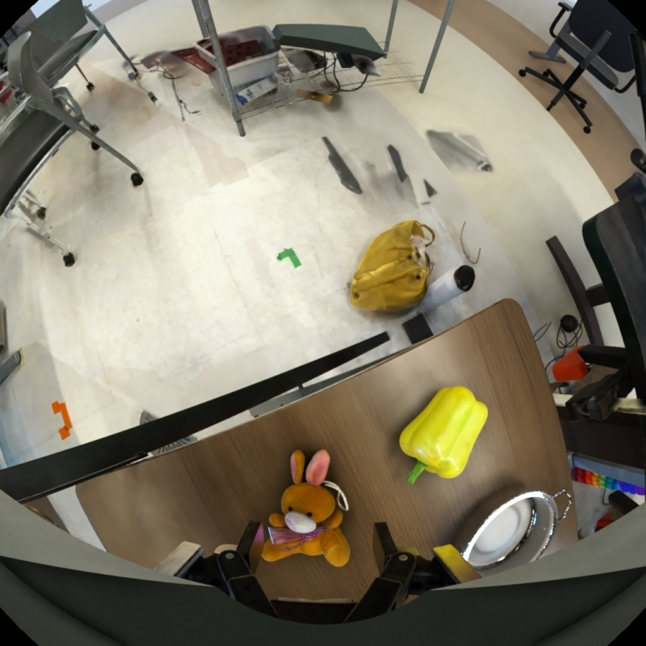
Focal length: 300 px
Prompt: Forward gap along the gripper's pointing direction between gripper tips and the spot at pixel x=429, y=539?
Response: 3.9cm

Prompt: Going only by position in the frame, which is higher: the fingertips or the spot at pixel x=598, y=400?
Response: the spot at pixel x=598, y=400

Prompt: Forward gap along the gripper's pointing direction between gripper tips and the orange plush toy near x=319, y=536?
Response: 1.0cm

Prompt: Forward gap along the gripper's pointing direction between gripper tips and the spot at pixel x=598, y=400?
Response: 1.5cm

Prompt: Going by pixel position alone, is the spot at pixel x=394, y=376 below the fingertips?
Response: no

